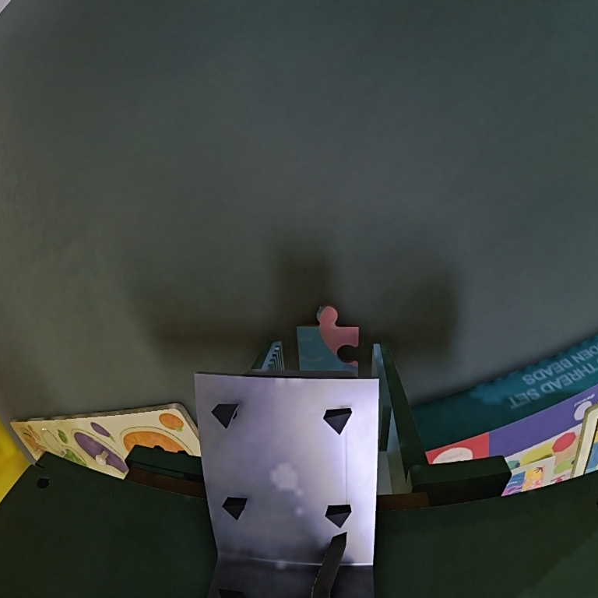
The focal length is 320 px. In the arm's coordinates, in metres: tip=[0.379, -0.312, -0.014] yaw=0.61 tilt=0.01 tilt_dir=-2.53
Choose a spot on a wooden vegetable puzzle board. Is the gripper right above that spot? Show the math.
Wooden vegetable puzzle board: pixel (60, 429)
Where the gripper would land: (327, 353)
Gap right in the image ≈ -0.247 m
Gap up in the image ≈ -0.096 m
Image right, in the arm's axes = (cos(yaw), sin(yaw)) = (cos(0.61), sin(0.61)) = (0.820, 0.573)
Image up, in the arm's axes = (-sin(yaw), cos(yaw)) = (-0.573, 0.820)
Move = gap right · image right + gap up · image up = -0.247 · (0.820, 0.573) + (-0.096) · (-0.573, 0.820) = (-0.148, -0.220) m
Goal = tip + move = (0.379, -0.312) + (-0.148, -0.220) = (0.231, -0.532) m
Length of the move = √((-0.148)² + (-0.220)²) = 0.265 m
Lined up (within 0.02 m)? 0.265 ≥ 0.02, so no
